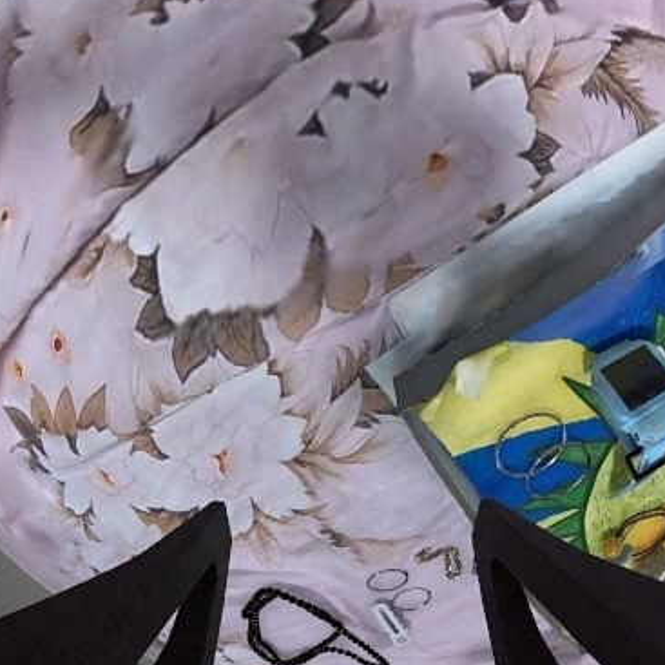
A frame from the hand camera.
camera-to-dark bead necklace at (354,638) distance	28.5 centimeters
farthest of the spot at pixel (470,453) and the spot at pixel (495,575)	The spot at pixel (470,453)
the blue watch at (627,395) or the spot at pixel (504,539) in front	The spot at pixel (504,539)
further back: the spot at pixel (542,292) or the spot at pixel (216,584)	The spot at pixel (542,292)
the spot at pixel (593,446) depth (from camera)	23.3 centimeters
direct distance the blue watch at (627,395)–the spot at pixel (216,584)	19.5 centimeters
